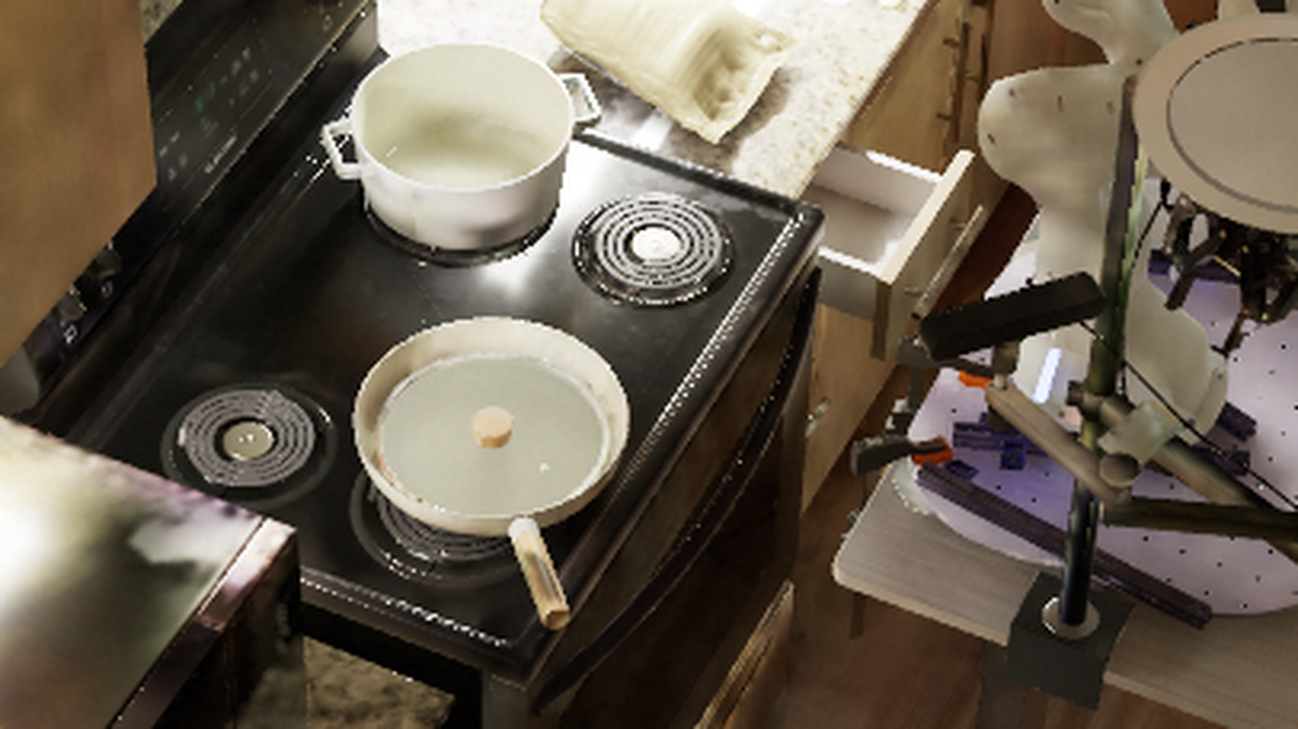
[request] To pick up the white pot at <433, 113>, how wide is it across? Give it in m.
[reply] Somewhere near 0.26 metres.
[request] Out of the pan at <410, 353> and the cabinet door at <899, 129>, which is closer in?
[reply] Closer: the pan
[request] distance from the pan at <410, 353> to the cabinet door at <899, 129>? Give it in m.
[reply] That's roughly 1.01 metres.
